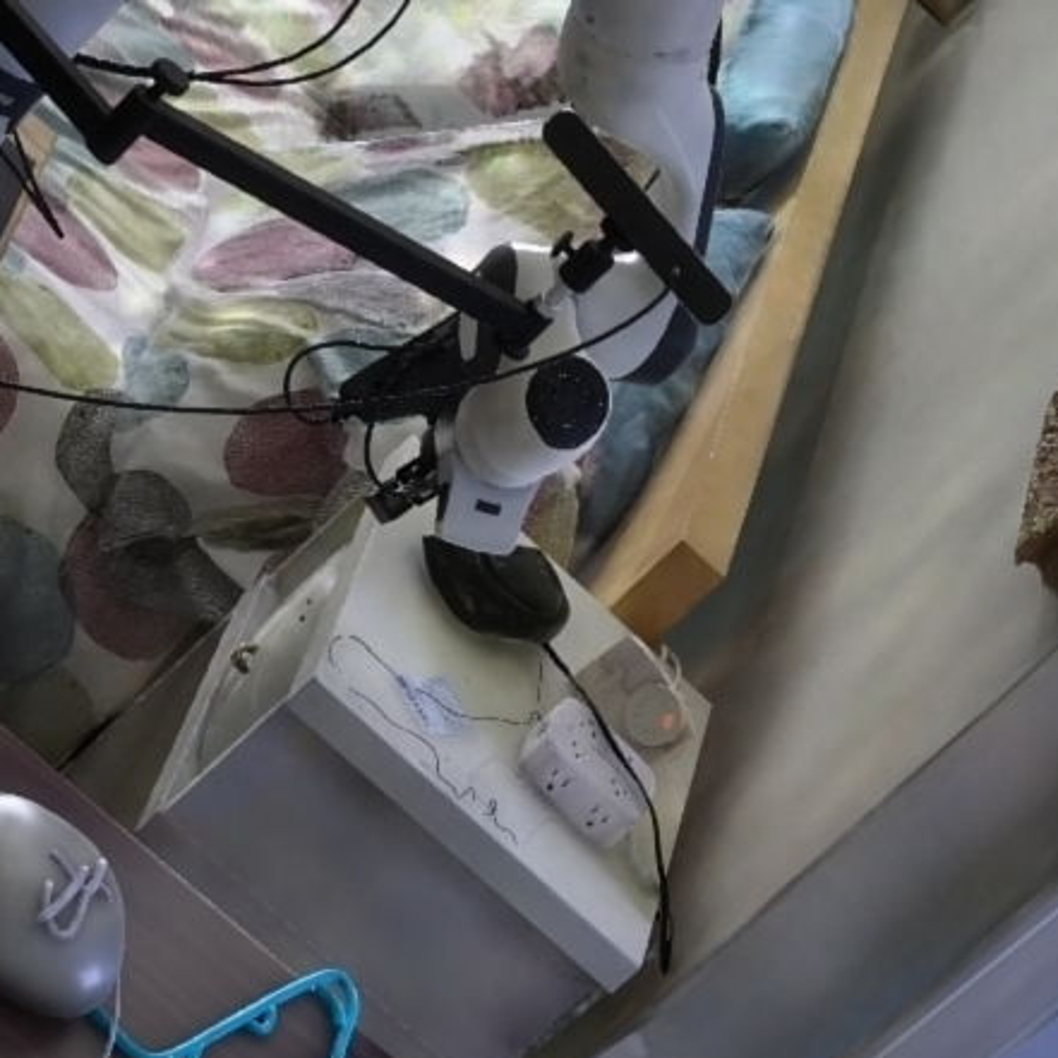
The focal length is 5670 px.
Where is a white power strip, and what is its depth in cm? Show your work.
Pixel: (572, 773)
Edges: (536, 724), (635, 823)
Apparent size = √((635 − 536)² + (823 − 724)²) = 140 px
Physical size ≈ 11.9 cm
Depth = focal length × physical size / apparent size = 5670 × 11.9 / 140 = 481.9 cm
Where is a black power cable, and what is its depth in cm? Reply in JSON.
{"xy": [665, 920], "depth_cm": 463.3}
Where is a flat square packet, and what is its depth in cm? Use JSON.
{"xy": [428, 713], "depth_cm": 454.6}
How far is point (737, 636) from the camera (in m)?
5.261
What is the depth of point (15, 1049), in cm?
365.6
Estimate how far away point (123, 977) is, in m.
3.797
